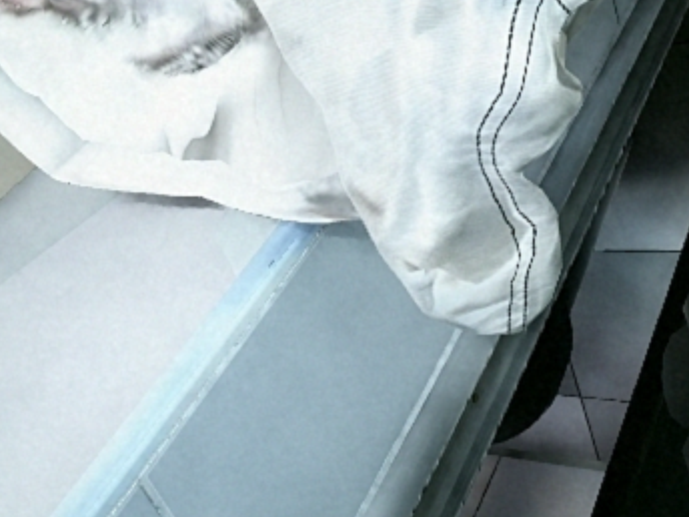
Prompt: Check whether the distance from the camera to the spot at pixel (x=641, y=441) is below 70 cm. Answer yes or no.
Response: yes

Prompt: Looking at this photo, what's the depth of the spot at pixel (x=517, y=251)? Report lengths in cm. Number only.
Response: 34.2

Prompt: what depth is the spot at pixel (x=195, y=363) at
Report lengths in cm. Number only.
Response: 37.6

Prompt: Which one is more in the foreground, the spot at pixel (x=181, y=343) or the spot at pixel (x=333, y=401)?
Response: spot at pixel (x=181, y=343)

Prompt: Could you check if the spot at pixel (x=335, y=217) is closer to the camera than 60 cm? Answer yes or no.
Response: yes

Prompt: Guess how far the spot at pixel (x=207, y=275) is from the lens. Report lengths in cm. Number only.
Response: 42.9

